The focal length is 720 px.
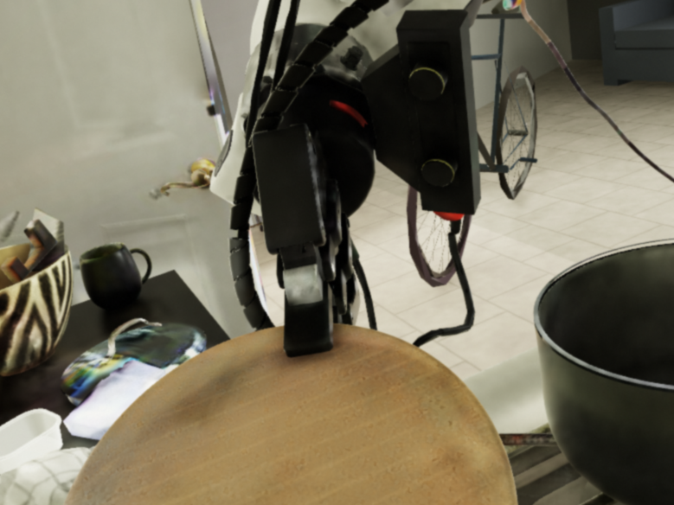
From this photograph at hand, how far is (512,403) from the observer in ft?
1.68

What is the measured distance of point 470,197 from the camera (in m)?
0.46

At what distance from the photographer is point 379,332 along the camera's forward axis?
0.32 m

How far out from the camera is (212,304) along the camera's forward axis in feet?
5.44

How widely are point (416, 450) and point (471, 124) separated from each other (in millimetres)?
223

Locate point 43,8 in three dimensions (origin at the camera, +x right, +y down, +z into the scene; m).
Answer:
(-0.591, -0.492, 1.473)

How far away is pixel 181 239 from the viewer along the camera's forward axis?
1616 millimetres

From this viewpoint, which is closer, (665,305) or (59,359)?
(665,305)

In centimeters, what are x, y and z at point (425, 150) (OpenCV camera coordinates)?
(5.5, -6.3, 44.2)

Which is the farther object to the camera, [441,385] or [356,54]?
[356,54]

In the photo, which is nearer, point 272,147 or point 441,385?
point 441,385

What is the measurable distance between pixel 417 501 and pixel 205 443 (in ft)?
0.30

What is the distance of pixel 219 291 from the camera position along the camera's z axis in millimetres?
1644

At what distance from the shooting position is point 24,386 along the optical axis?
1.11 metres

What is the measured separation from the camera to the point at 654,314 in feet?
1.46

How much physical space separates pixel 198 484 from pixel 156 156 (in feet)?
4.41

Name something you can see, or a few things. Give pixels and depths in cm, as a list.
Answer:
- dark mug (115,279): 130.3 cm
- black saucepan (657,338): 44.9 cm

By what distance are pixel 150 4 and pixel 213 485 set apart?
1341mm
